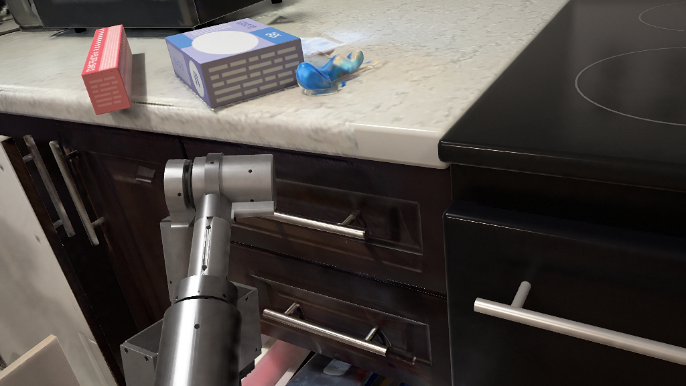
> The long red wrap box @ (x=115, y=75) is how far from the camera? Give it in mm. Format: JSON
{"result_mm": 680}
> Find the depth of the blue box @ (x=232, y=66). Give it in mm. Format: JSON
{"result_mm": 646}
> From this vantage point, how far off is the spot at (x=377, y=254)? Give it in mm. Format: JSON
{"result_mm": 662}
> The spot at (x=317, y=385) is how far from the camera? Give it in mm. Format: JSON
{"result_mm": 820}
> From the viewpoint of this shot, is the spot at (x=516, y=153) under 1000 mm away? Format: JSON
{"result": true}
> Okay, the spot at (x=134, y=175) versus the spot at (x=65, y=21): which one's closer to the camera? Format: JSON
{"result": "spot at (x=134, y=175)"}
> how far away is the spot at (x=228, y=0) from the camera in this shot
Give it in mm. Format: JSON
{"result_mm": 1051}
